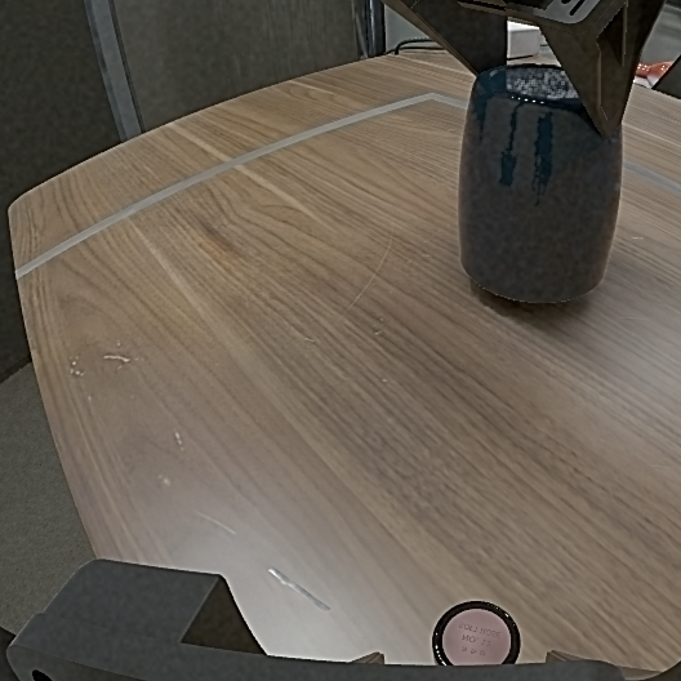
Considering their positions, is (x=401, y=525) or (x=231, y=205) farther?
(x=231, y=205)

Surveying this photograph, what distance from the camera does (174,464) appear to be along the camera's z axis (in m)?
0.235

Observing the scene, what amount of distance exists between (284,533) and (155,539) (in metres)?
0.058

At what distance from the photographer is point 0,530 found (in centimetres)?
128.3

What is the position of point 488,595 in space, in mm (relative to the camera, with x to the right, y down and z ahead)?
(50, 91, 168)

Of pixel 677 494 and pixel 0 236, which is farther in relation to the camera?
pixel 0 236

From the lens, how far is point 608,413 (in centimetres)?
21.6

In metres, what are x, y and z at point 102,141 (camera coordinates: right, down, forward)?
(-0.808, -0.659, 1.582)

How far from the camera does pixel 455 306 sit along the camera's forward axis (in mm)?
283

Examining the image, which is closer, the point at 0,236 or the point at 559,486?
the point at 559,486

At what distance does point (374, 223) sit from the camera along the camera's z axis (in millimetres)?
357

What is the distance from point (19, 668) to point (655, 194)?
44.5cm

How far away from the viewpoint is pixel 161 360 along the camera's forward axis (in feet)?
0.947

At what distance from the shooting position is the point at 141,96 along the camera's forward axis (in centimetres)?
155.8

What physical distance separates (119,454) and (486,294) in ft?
0.694

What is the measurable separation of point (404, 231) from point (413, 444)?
17.0 centimetres

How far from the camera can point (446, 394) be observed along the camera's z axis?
0.240 m

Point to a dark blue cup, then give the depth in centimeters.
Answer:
[523,185], 21.6 centimeters
